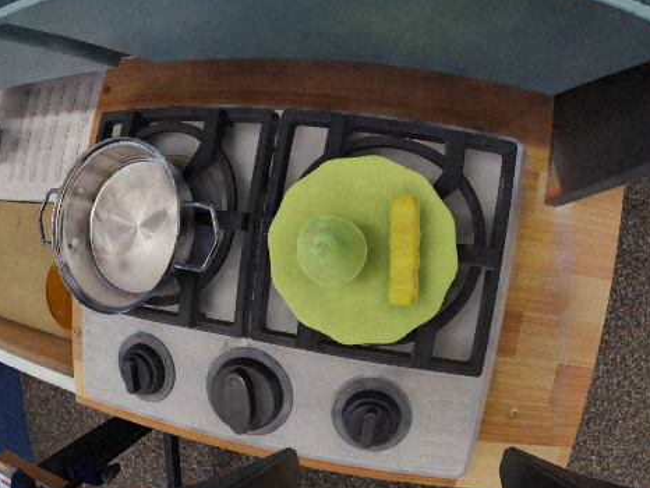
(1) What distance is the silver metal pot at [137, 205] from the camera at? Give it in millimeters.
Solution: I'd estimate 239 mm.
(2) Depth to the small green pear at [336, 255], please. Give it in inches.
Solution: The depth is 6.8 in.
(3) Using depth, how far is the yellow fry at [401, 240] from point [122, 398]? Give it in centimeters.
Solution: About 23.0 cm.
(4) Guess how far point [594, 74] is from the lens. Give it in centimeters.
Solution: 12.9 cm from the camera.
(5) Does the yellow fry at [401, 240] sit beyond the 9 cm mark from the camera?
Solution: yes
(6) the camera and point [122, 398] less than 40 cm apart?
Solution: yes
